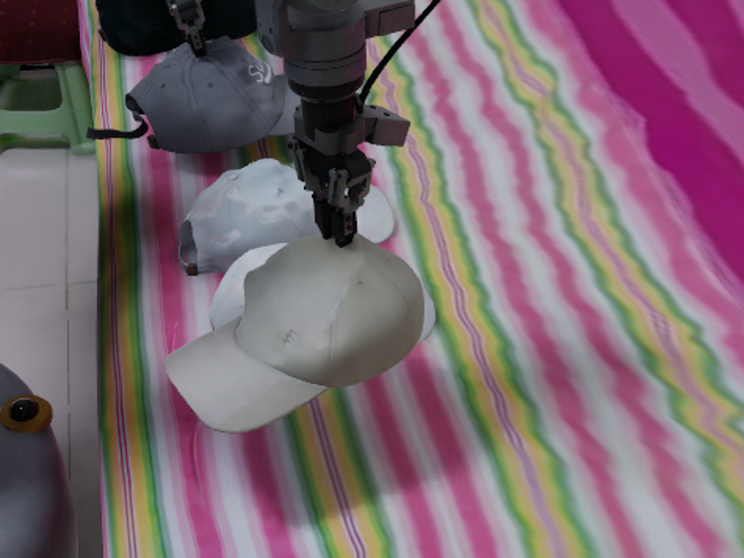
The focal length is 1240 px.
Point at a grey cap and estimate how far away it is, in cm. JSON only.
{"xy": [190, 121], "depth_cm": 166.7}
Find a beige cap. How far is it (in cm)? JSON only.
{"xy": [343, 320], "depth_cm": 117.2}
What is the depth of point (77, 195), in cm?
255.0
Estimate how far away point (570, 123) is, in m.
1.838
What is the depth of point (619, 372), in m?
1.443
